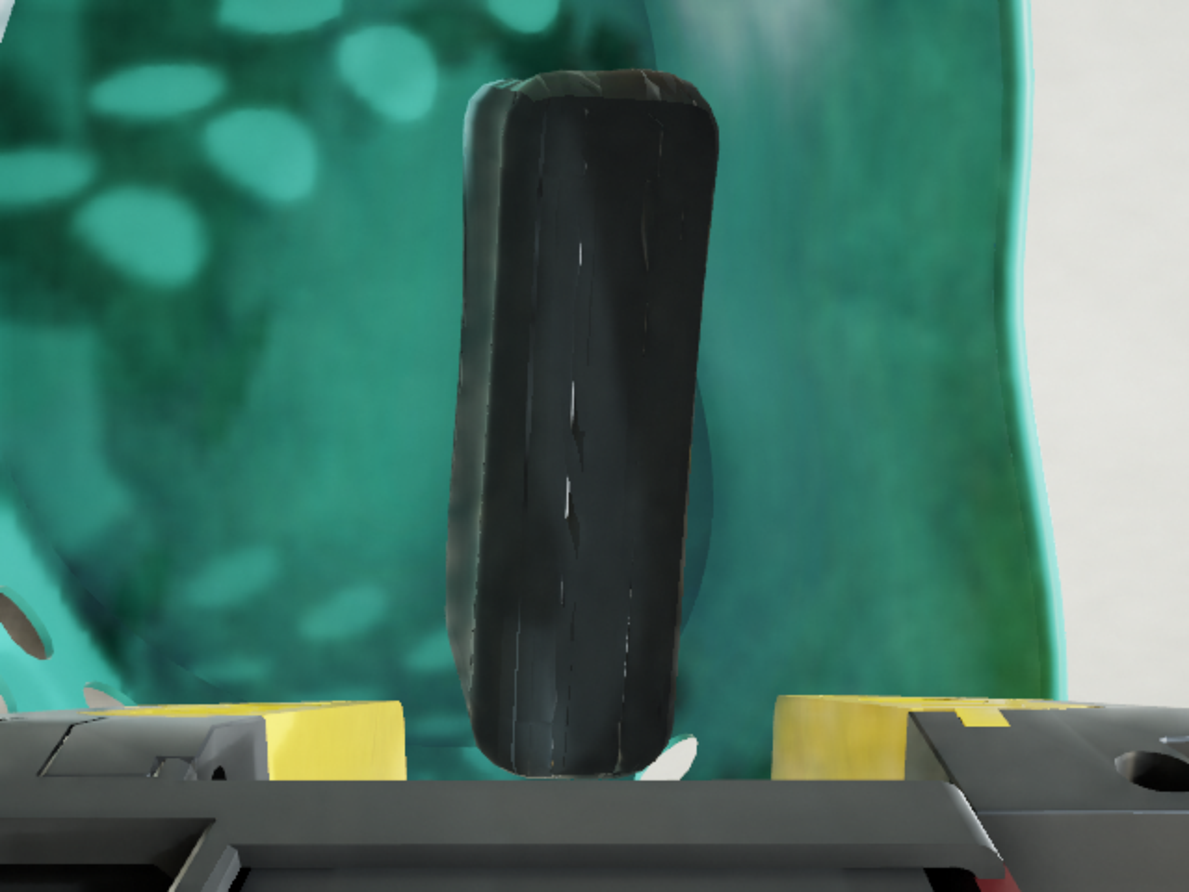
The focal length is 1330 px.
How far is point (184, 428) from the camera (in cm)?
23.3
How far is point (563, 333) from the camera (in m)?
0.176
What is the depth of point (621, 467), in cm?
18.5
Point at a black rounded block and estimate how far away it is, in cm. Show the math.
Location: (530, 459)
Opposite edges: (565, 778), (593, 70)
Span in the image = sqrt((593 - 565)^2 + (778 - 70)^2) = 709 px
Real span: about 9.9 cm
Distance = focal length * real span / span in the image = 1330 * 9.9 / 709 = 18.6 cm
